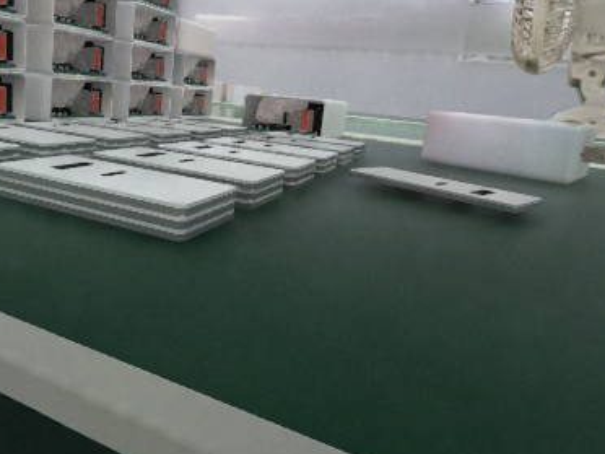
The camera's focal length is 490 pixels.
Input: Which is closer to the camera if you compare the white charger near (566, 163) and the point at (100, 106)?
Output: the white charger near (566, 163)
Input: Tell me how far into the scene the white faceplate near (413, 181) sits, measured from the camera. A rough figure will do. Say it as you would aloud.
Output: sixteen centimetres
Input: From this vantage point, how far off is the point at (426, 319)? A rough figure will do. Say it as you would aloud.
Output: seven centimetres
